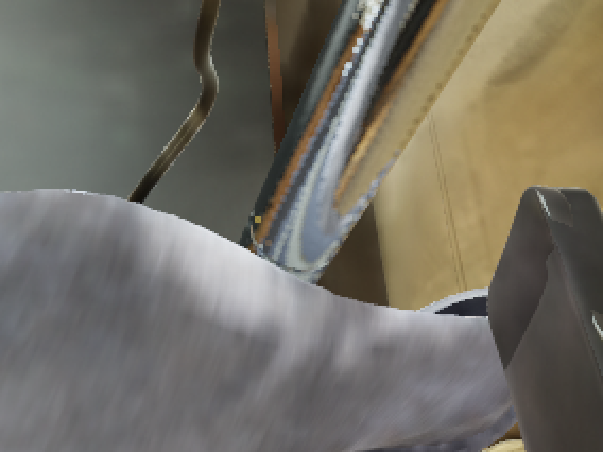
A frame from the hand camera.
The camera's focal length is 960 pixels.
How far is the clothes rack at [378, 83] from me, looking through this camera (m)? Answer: Roughly 0.177 m.
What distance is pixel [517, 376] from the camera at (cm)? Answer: Roughly 10.6 cm.
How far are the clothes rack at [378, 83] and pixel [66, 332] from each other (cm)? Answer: Roughly 7.3 cm.
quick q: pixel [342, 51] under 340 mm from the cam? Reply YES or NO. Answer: YES.
